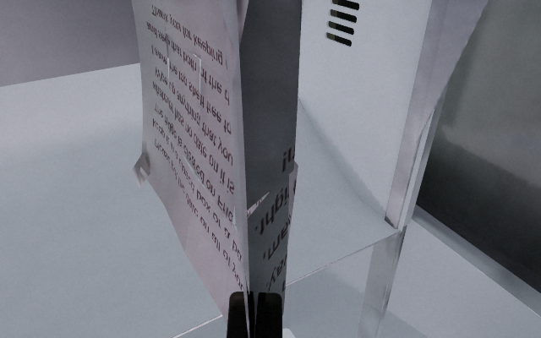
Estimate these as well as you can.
The range offset of point (372, 85) beyond point (258, 209) is 0.38 m.
Of point (167, 118) and point (389, 30), the one sitting further away is point (389, 30).
From point (258, 209) to point (171, 210) it is 0.20 m.
In the real scene, point (8, 296) and point (167, 118) are separated by 0.30 m, point to point.
The straight-line distance between point (312, 68) and point (389, 30) is 0.15 m.
